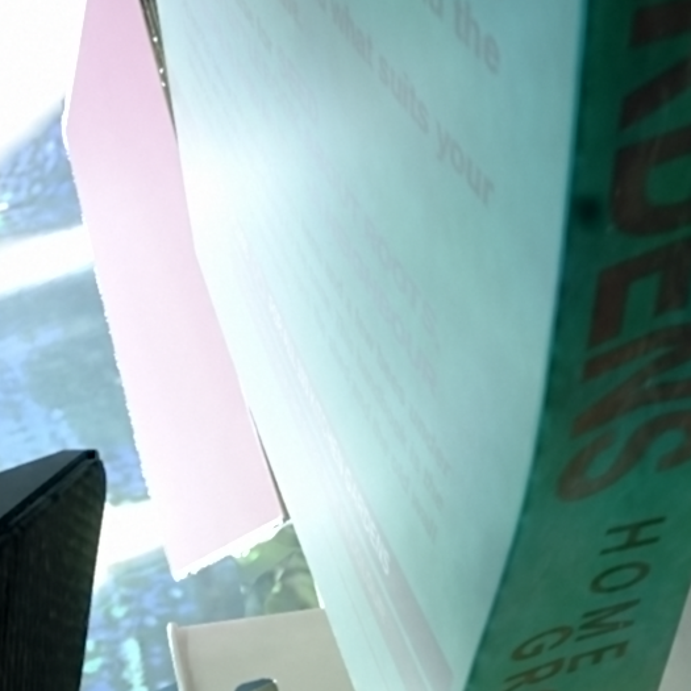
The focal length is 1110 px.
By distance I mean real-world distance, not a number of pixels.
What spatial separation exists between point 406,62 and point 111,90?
50.8 centimetres

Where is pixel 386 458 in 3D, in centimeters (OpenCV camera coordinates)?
(0.5, 1.5, 14.5)

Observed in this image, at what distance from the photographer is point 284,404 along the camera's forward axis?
203 millimetres

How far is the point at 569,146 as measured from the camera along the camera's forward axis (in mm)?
80

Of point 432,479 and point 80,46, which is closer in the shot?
point 432,479

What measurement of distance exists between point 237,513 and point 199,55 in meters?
0.357

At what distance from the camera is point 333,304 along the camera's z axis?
15.2cm

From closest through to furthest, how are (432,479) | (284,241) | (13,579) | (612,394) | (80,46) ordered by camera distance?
(13,579) < (612,394) < (432,479) < (284,241) < (80,46)

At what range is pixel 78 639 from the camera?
89mm

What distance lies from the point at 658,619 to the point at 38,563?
0.088 m

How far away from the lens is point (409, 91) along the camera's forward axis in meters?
0.106

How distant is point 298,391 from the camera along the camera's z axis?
0.187m

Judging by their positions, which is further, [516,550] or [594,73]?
[516,550]

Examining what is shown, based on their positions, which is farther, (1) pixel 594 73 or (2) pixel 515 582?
(2) pixel 515 582

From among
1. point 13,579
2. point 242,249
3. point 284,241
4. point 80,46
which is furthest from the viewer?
point 80,46

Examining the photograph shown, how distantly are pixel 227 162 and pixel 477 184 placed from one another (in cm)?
11.1

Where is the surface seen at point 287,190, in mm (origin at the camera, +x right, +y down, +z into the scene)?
(-8, -23, 161)

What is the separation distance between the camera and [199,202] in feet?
0.833

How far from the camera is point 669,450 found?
114 millimetres

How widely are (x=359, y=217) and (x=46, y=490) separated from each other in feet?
0.194

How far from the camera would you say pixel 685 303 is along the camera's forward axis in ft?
0.324

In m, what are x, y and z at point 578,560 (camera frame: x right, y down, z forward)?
(0.026, 0.024, 0.123)

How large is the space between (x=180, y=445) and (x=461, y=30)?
1.701ft
